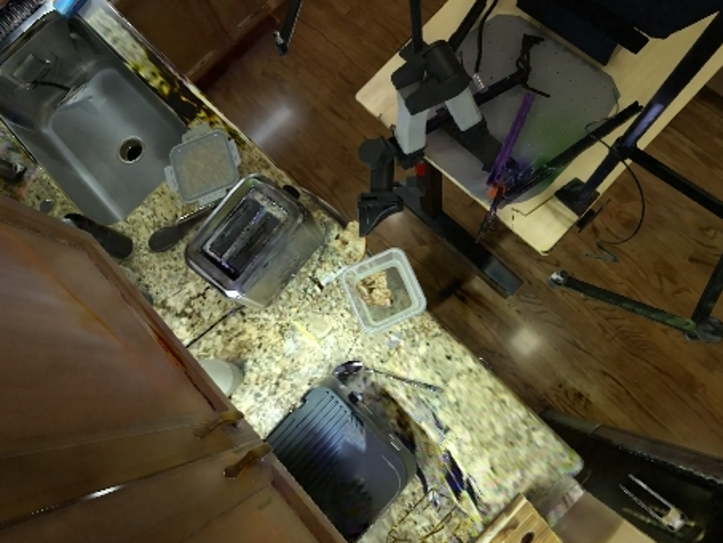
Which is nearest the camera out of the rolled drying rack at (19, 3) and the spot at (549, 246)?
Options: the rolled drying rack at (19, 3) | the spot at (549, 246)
the spot at (549, 246)

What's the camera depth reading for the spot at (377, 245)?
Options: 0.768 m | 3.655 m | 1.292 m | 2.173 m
2.173 m

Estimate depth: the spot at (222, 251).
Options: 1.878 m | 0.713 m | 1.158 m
1.158 m

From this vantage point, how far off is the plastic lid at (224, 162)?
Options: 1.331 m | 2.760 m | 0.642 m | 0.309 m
1.331 m

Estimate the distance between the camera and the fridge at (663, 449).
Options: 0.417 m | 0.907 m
0.907 m

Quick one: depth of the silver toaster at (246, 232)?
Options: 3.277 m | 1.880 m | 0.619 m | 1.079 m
1.079 m

